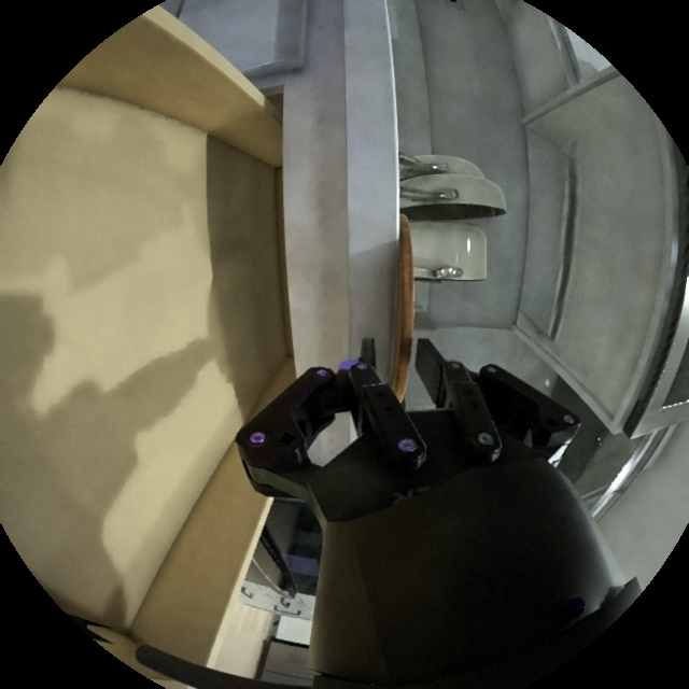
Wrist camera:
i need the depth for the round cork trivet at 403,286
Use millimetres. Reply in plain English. Estimated at 167 millimetres.
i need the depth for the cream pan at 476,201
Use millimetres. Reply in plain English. Estimated at 420 millimetres.
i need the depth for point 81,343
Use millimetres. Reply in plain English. Estimated at 104 millimetres.
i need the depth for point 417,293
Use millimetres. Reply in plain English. Estimated at 819 millimetres.
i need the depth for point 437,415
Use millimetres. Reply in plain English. Estimated at 96 millimetres.
